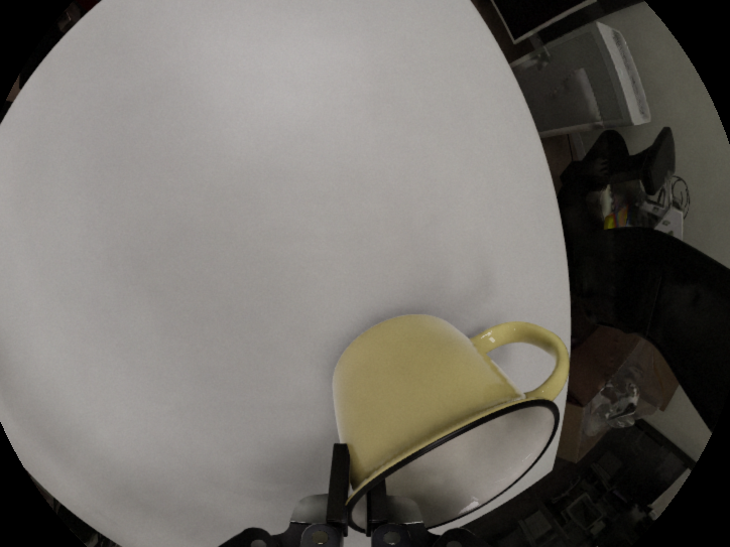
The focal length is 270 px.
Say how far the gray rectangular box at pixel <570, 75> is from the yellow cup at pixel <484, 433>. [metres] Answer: Approximately 1.077 metres
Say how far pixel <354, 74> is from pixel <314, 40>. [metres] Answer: Approximately 0.031 metres
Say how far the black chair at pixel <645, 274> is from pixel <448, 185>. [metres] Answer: Approximately 0.533 metres
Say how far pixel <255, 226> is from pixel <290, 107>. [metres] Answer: Approximately 0.064 metres
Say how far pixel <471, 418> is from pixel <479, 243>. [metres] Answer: Approximately 0.114 metres
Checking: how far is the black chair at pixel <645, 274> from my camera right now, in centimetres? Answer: Approximately 31.8 centimetres
